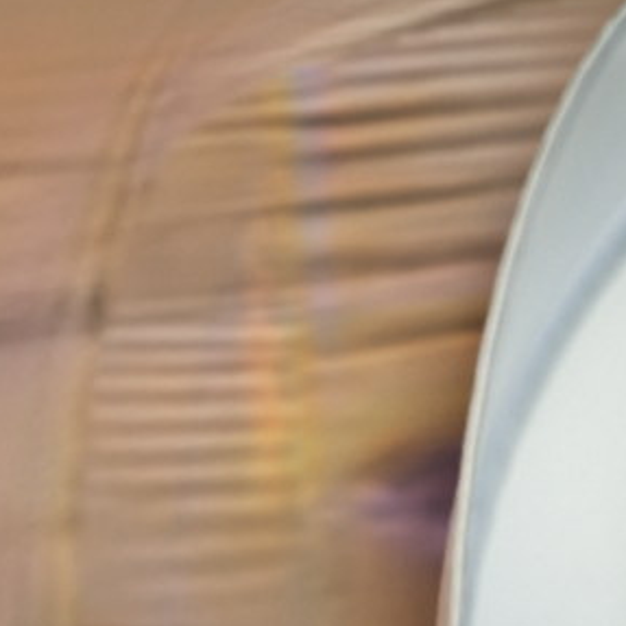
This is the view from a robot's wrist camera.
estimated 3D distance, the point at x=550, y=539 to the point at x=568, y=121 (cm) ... 5
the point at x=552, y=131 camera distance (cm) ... 13
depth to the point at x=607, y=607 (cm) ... 16
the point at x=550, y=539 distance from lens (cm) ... 16
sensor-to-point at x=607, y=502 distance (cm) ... 16
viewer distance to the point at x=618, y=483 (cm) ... 16
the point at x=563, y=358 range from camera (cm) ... 17
